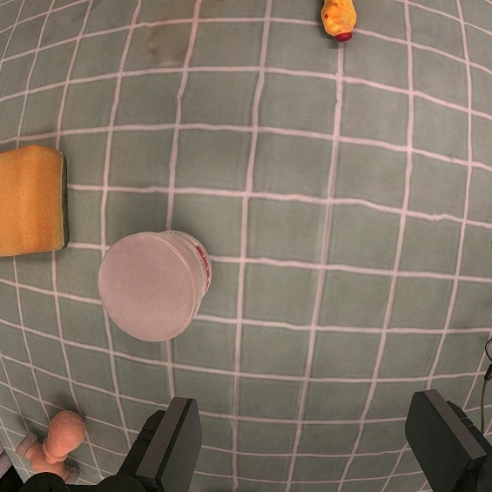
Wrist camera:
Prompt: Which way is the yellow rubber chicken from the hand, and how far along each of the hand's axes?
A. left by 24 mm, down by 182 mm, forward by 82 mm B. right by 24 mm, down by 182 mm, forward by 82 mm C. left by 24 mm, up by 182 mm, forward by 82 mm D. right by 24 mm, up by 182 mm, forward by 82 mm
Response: D

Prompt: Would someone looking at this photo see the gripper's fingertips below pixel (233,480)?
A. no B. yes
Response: A

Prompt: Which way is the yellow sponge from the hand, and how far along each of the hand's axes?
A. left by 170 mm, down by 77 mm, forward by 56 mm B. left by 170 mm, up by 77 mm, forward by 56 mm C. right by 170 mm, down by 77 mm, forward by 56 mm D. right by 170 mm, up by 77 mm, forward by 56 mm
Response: B

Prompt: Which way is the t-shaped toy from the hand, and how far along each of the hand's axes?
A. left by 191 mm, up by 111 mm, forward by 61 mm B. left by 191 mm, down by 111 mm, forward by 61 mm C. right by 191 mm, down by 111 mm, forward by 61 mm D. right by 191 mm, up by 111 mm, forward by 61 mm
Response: B

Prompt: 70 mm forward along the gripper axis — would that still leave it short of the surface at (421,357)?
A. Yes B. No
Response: A

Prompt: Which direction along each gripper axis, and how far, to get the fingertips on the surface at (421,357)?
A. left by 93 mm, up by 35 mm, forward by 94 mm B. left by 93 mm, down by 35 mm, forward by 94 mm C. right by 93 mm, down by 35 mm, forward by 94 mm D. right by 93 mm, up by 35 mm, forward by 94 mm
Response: C

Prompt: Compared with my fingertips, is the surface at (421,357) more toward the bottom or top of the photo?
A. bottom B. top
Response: B

